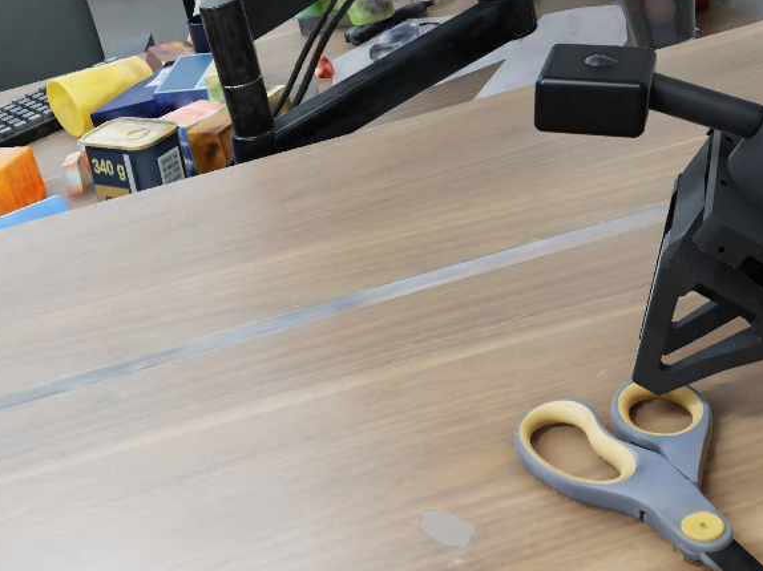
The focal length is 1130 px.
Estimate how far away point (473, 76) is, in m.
1.207
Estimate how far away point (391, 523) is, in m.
0.487
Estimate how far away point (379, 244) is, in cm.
71.2
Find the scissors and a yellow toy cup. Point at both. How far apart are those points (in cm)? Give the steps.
Scissors: pixel (666, 485), depth ≈ 44.9 cm
Yellow toy cup: pixel (76, 97), depth ≈ 129.4 cm
Gap in the image plane ≈ 52.3 cm
Depth gap = 129.4 - 44.9 = 84.5 cm
Straight-line distance = √(gap in the image plane² + depth gap²) = √(52.3² + 84.5²) = 99.4 cm
